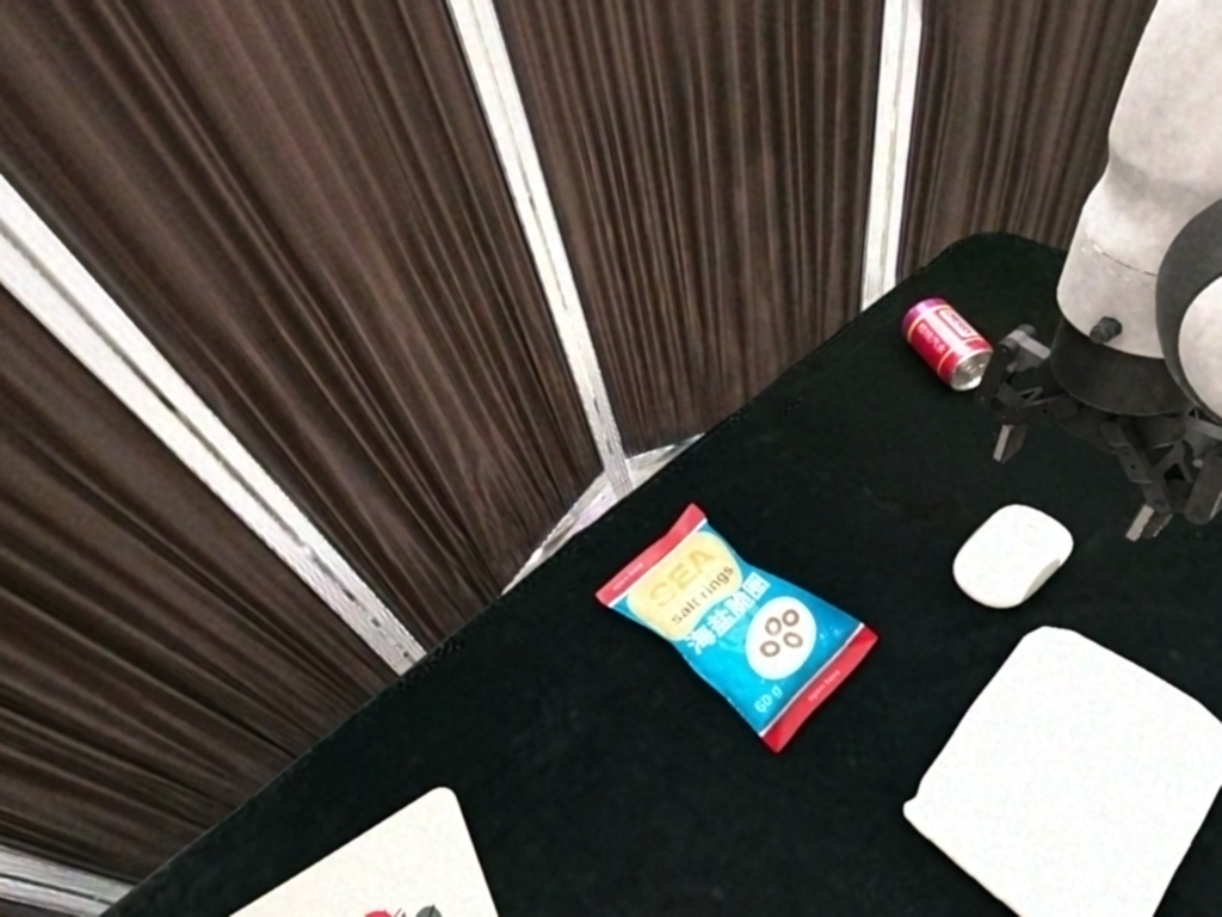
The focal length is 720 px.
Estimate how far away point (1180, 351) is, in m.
0.239
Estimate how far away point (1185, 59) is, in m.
0.268
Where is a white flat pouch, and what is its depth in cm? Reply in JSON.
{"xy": [1047, 835], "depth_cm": 45.1}
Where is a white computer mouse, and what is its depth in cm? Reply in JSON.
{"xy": [1011, 565], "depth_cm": 55.5}
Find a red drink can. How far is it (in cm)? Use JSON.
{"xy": [949, 352], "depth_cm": 68.7}
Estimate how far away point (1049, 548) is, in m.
0.557
